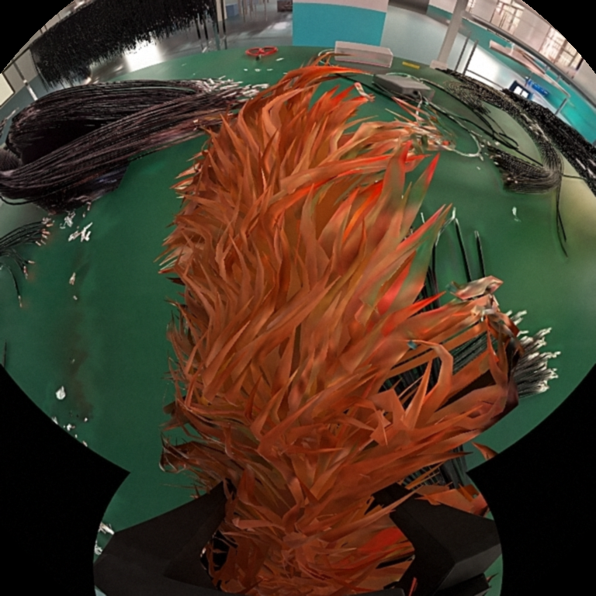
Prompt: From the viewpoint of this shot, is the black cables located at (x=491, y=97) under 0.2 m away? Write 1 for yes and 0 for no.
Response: 0

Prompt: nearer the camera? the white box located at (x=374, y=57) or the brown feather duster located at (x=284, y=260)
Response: The brown feather duster is nearer the lens.

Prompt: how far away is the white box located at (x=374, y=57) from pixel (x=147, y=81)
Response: The distance is about 0.527 m.

